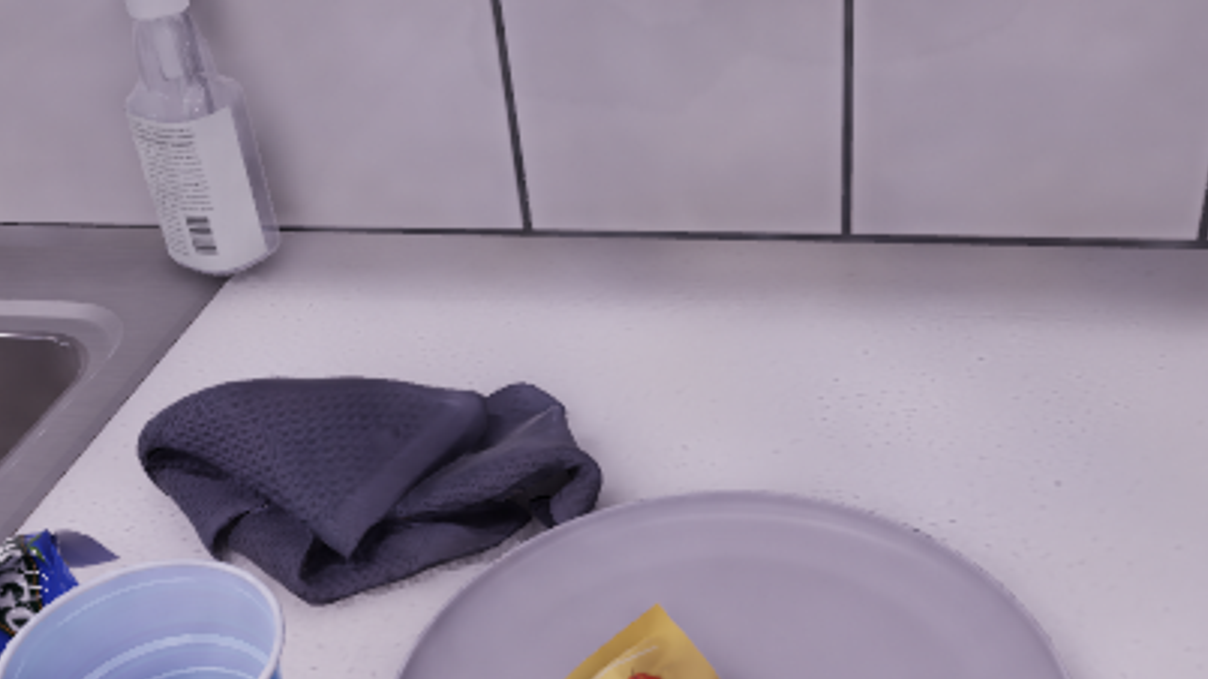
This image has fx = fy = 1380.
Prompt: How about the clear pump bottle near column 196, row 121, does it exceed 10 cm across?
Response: no

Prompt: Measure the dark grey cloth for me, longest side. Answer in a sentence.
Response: The estimated length of the dark grey cloth is 19.3 cm.

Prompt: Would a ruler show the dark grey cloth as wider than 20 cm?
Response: no

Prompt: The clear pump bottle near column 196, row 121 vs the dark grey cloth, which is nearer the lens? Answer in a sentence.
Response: Comparing how far the clear pump bottle near column 196, row 121 and the dark grey cloth are from the camera, the nearer is the dark grey cloth.

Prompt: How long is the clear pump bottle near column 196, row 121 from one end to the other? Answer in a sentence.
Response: Based on the photo, the length of the clear pump bottle near column 196, row 121 is estimated at 15.9 cm.

